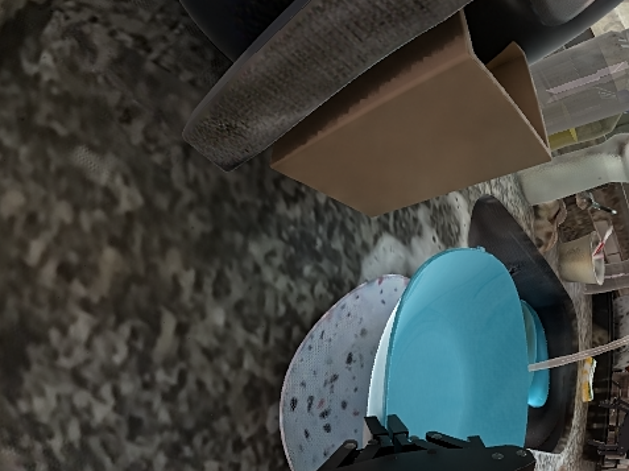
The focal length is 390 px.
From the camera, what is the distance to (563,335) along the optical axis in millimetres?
736

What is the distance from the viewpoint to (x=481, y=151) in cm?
15.6

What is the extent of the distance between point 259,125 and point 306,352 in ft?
0.439

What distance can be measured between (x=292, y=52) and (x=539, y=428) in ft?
2.865

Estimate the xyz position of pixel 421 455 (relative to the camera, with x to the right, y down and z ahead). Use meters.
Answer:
(0.040, 0.080, 0.125)

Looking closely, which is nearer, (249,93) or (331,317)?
(249,93)

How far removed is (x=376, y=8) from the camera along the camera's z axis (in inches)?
4.23

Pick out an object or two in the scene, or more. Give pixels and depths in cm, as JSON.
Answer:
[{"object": "beige tub", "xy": [572, 251], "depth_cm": 63.6}, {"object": "white bottle", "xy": [563, 177], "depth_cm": 50.7}]

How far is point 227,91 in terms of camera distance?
14.8cm

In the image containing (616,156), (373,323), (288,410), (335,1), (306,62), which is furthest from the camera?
(616,156)

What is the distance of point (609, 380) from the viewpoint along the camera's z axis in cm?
70.4

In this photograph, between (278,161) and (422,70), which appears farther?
(278,161)

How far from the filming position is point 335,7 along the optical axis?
0.111 meters

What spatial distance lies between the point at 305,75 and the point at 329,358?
0.174m

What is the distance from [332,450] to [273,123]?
0.203m

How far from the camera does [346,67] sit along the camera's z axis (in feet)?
0.421

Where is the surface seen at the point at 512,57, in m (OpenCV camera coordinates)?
(0.106, -0.095, 0.177)

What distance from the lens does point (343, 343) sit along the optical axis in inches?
9.98
